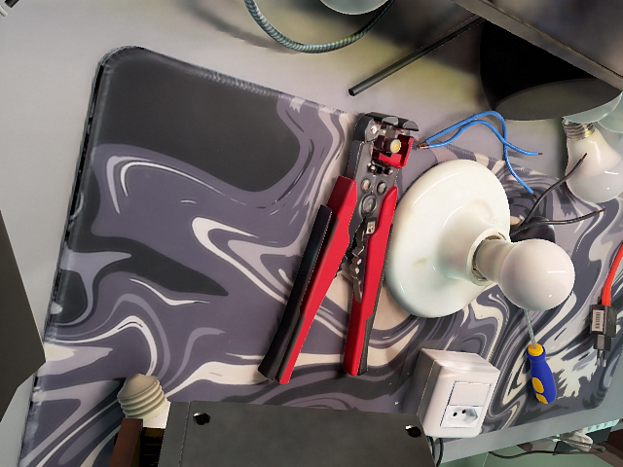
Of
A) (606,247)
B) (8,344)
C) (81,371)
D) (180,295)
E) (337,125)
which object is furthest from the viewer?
(606,247)

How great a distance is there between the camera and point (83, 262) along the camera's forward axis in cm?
32.7

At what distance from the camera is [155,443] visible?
185mm

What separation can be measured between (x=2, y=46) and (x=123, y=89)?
0.194ft

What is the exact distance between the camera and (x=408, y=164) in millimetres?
463

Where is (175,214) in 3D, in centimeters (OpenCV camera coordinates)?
(-8.1, -1.1, 35.2)

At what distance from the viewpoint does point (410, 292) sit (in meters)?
0.486

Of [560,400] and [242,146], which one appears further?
[560,400]

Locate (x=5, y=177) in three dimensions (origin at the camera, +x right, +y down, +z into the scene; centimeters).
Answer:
(-15.3, -2.8, 29.3)

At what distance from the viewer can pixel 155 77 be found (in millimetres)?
321

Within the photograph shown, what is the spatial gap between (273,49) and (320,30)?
3.8cm

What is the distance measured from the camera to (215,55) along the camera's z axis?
1.120ft

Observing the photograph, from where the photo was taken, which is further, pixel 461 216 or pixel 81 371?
pixel 461 216

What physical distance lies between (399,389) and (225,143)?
306 mm

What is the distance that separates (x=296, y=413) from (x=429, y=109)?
0.329 metres

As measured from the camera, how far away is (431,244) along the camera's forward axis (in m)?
0.478

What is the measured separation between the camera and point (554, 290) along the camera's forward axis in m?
0.407
